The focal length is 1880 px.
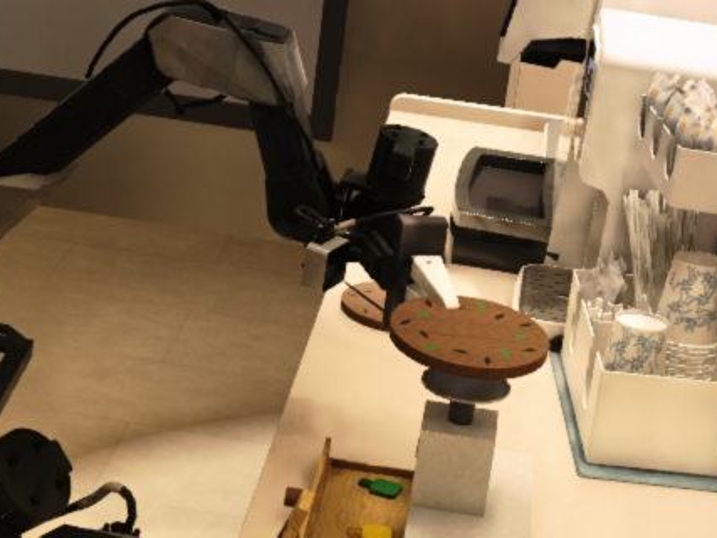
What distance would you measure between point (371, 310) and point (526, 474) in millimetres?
468

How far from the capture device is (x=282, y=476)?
5.680 feet

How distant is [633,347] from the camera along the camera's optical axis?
5.936ft

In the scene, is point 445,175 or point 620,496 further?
point 445,175

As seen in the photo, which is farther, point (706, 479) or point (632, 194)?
point (632, 194)

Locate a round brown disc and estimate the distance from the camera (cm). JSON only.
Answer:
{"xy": [437, 335], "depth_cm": 156.8}

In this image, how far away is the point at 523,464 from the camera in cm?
170.7

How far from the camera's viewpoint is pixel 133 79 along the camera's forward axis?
1.738m

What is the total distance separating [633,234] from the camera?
2005 mm

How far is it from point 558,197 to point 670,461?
52.3cm

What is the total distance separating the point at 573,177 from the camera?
2246 mm

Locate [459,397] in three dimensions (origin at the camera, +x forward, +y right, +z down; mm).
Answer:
(1564, 84, 107)

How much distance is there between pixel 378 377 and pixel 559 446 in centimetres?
21.7

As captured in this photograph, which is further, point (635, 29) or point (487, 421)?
point (635, 29)

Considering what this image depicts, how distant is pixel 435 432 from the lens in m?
1.580

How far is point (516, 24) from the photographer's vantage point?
227.3 cm

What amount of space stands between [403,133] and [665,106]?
1.037 feet

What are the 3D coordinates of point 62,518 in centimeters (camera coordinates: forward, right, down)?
(340.9, -53.6, 45.3)
